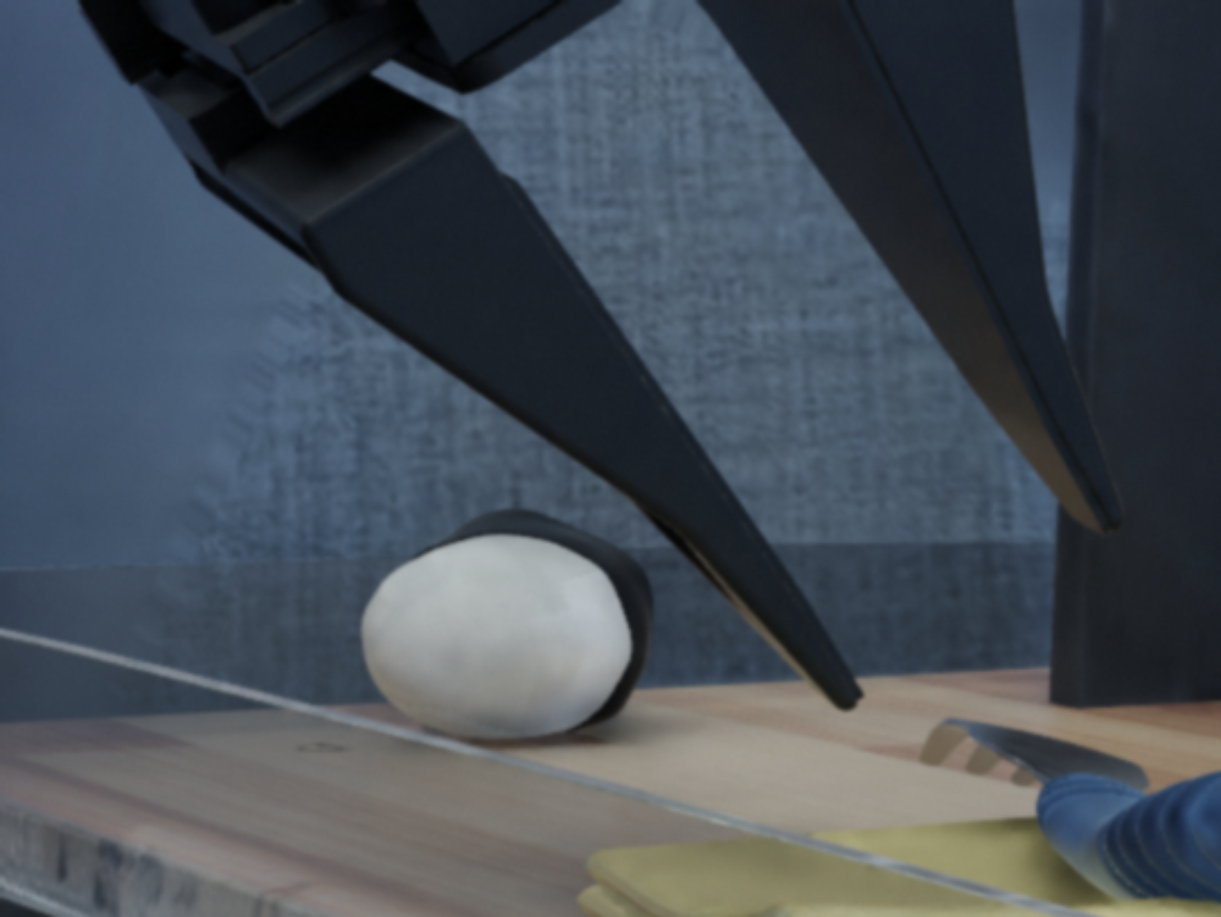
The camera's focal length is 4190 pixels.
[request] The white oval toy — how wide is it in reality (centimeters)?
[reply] 4.9 cm
